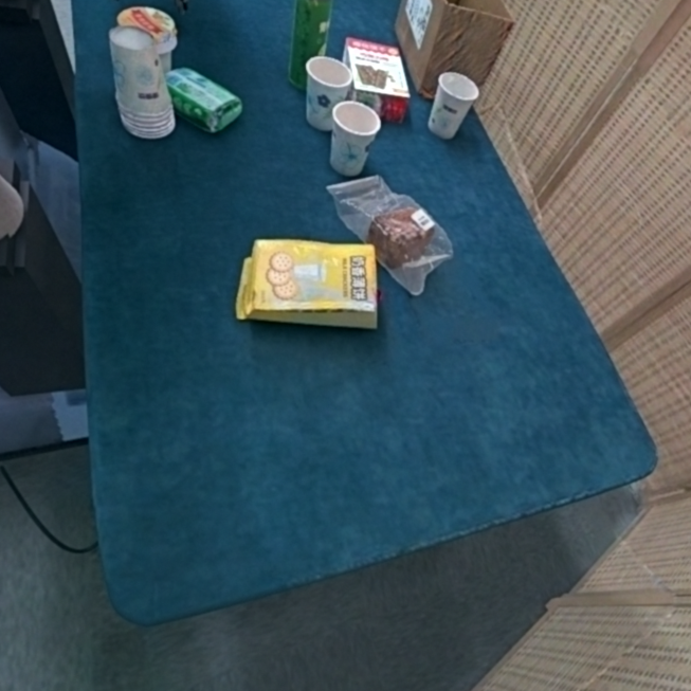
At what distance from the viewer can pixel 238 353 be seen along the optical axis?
0.560 m

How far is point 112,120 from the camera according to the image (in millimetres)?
719

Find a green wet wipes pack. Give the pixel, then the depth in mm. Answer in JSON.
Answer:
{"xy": [195, 99], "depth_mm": 729}

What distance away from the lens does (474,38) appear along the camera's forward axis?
84.7 cm

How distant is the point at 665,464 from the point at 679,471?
0.145 feet

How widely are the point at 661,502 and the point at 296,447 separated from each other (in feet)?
4.480

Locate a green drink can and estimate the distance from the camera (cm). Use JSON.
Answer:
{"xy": [313, 32], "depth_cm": 77.5}

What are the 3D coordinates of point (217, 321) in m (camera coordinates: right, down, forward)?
(-0.158, -0.026, 0.578)

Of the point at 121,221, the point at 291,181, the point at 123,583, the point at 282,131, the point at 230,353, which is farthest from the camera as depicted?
the point at 282,131

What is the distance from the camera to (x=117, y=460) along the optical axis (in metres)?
0.470

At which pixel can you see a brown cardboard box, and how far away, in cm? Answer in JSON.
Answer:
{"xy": [464, 3], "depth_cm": 98.0}

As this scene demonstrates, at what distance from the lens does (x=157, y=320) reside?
563mm

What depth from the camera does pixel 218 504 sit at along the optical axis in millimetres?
465

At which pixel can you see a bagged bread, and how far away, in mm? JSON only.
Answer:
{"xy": [415, 243], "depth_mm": 643}

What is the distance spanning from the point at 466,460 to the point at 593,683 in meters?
0.618

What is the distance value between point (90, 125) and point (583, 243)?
4.172 ft

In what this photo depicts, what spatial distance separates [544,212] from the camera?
1437 millimetres

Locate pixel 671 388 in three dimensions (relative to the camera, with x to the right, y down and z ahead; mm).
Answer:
(944, 131, 1231)

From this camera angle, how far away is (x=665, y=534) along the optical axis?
3.687 feet

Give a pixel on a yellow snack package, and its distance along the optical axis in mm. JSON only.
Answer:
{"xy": [296, 291], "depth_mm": 563}

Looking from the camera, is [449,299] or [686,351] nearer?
[449,299]

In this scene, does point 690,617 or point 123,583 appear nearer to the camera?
point 123,583
